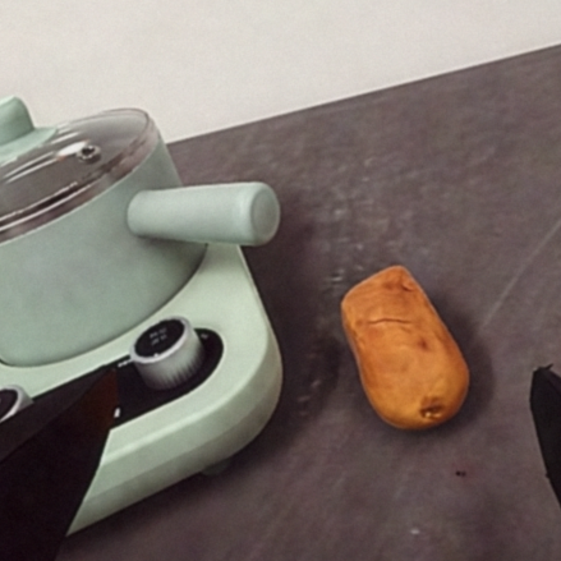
**Could you estimate how far pixel x=295, y=502 is from the camera (centimeters)? Just the number.**
29.6

**Pixel x=368, y=145 and pixel x=364, y=70: how much farther off is the second one (centimeters)? Just the number.**
11.5

**Estimate the distance that separates the orange brown food at x=426, y=394 and pixel x=368, y=145. Answer in centimeters. Just the number.**
36.4

**How much is the distance from the small green pot at x=151, y=234 to pixel x=274, y=329 (centimeters)? Just the number.**
11.3

